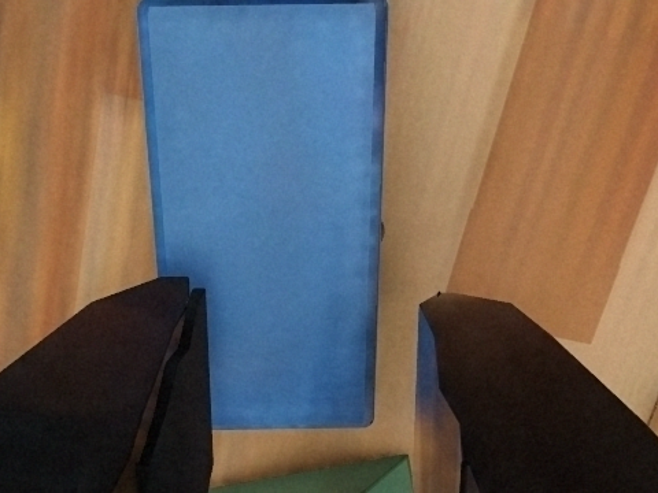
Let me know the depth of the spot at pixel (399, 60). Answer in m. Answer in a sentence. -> In camera coordinates, the spot at pixel (399, 60) has a depth of 0.128 m.
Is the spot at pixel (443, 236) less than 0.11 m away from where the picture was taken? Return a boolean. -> False
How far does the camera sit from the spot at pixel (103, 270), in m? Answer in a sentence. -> The camera is separated from the spot at pixel (103, 270) by 0.140 m.
